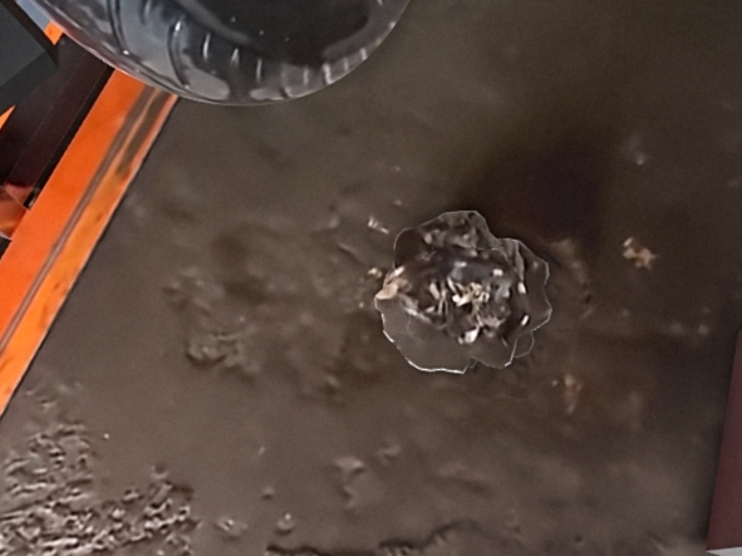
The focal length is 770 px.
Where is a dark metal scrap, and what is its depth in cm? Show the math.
Location: (455, 267)
Endpoints: (394, 255), (532, 346)
Span in the image = √((532 - 394)² + (346 - 255)²) = 165 px
True span ≈ 11.1 cm
Distance = focal length · true span / span in the image = 770 · 11.1 / 165 = 51.8 cm
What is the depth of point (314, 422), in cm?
50.7
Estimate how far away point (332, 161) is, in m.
0.59
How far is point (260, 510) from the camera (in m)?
0.49
